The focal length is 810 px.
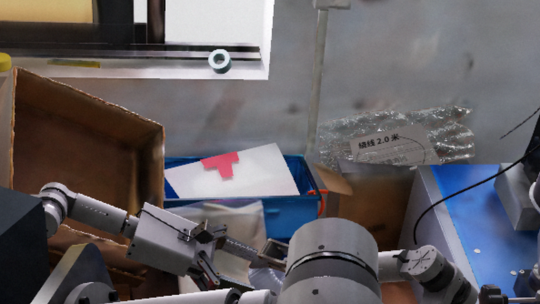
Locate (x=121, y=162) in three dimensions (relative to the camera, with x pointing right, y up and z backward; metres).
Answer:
(-0.323, -0.023, -1.770)

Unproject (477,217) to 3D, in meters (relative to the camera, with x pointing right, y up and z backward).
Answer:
(0.427, -0.134, -1.659)

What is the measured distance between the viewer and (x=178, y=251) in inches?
47.21

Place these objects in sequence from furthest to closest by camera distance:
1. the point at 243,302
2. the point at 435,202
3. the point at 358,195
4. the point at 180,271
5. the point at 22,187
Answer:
the point at 358,195 → the point at 435,202 → the point at 22,187 → the point at 180,271 → the point at 243,302

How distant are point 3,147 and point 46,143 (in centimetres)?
15.6

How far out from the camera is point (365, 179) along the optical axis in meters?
1.85

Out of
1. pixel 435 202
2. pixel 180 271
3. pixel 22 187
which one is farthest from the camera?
pixel 435 202

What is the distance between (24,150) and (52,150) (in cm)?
6.3

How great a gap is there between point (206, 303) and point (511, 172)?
121.7 centimetres

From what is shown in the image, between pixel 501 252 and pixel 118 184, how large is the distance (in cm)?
80.4

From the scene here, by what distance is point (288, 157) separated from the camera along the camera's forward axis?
189.6cm

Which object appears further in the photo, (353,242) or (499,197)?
(499,197)

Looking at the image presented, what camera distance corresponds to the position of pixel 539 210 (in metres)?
1.41

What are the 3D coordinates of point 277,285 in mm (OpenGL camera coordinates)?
(12, -203, -1231)

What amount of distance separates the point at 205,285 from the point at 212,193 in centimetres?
55.8

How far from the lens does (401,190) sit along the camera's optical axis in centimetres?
188.3

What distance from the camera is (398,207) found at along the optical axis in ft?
6.26

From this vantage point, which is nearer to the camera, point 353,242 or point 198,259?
point 353,242

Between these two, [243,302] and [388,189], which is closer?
[243,302]

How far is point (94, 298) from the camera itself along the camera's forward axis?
639 millimetres

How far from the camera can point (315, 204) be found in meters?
1.75

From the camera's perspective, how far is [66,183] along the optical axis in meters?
1.66

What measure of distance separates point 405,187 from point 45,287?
53.44 inches
